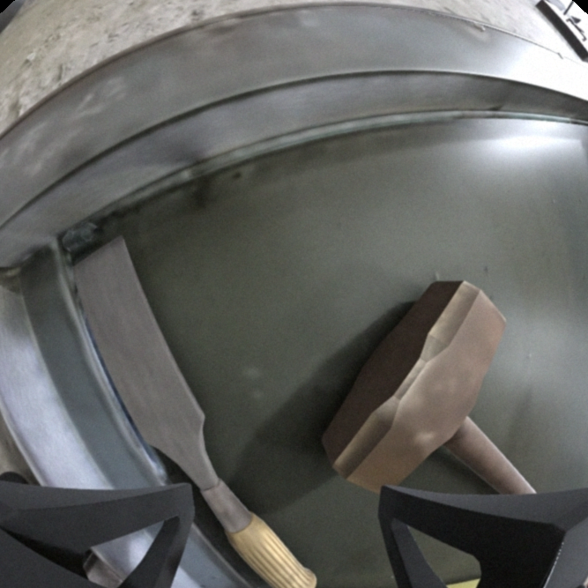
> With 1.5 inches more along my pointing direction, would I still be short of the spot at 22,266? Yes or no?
No.
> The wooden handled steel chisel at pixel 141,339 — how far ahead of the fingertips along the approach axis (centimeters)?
3.4 centimeters.
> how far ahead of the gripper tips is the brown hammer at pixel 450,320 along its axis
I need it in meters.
0.016 meters.
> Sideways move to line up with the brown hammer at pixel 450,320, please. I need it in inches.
Right: 2.7 inches.
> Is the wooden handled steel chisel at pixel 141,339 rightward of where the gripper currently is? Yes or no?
No.
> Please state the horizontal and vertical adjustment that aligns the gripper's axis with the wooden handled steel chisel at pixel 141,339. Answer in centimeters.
Left: 7.0 centimeters / up: 5.8 centimeters.
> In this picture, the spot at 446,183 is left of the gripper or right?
Right.
